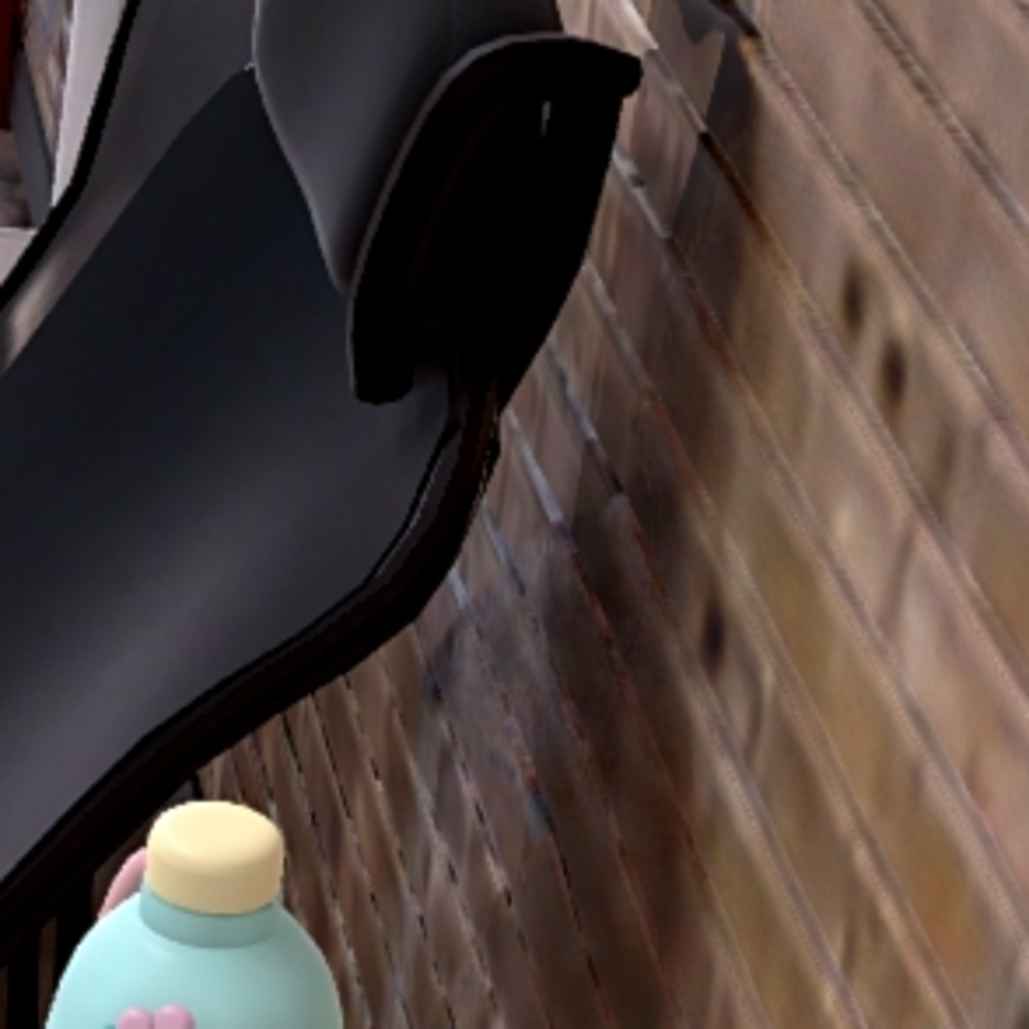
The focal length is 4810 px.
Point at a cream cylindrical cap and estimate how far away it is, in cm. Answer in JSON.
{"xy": [236, 838], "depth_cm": 118.7}
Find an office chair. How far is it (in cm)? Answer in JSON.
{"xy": [47, 687], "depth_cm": 201.7}
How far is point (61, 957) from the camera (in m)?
2.602
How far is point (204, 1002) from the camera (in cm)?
118.5
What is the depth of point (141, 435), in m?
2.117
